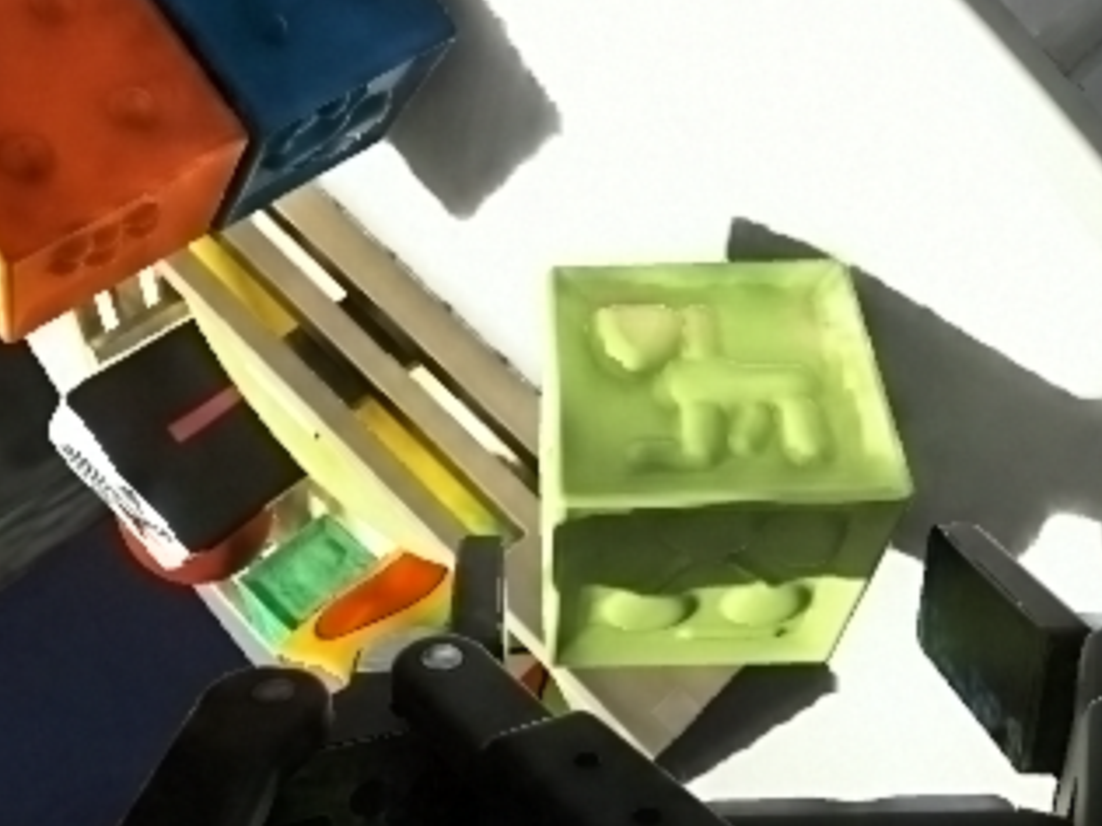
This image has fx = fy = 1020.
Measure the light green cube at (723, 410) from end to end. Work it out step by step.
Actual size ≈ 7.4 cm
Edges: (721, 263), (729, 664)
Size in the image = √((729 - 721)² + (664 - 263)²) = 401 px
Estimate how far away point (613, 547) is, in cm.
16.5
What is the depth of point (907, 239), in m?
0.17
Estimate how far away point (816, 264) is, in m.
0.18
